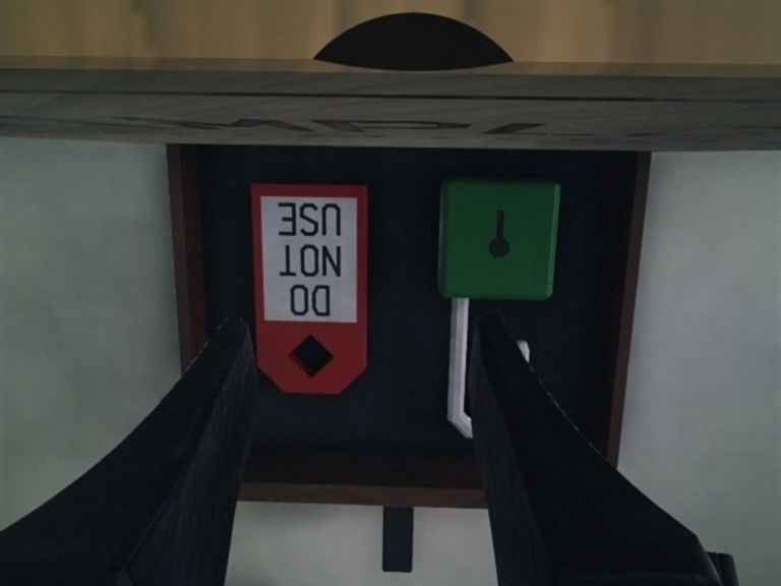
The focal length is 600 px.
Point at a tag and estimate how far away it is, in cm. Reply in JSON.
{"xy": [308, 218], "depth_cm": 18.8}
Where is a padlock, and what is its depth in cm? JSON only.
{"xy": [505, 250], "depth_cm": 17.7}
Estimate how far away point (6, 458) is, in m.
0.23
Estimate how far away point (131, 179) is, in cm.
20.4
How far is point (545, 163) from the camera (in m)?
0.19
